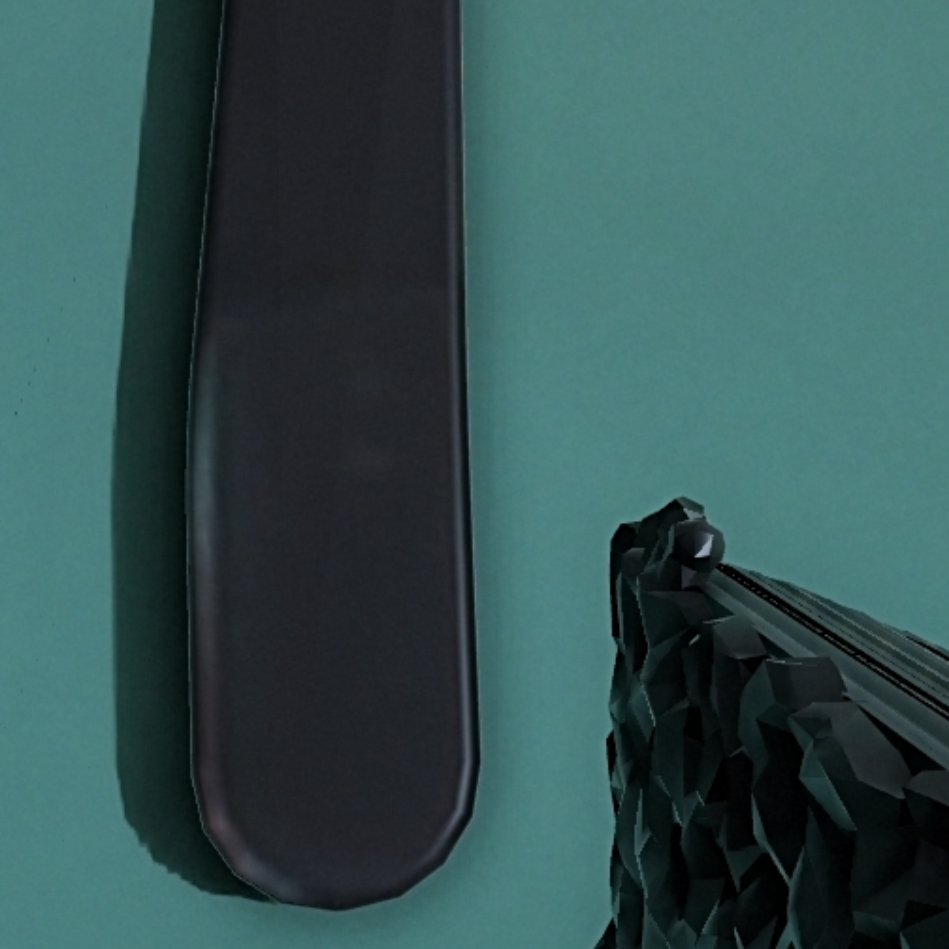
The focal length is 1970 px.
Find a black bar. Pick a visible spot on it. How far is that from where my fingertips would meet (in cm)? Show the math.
Where the fingertips would meet: pixel (168, 689), depth ≈ 8.2 cm
Black bar: pixel (336, 665), depth ≈ 12.7 cm
Forward = object depth − fingertip depth = 12.7 − 8.2 = 4.5 cm
Right of the fingertips ≈ 0.7 cm
Down from the fingertips ≈ 0.3 cm
Straight-line distance = √(forward² + right² + down²) = √(4.5² + 0.7² + 0.3²) = 4.6 cm
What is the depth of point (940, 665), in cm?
5.5
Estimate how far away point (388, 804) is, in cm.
12.5
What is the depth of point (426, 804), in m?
0.125
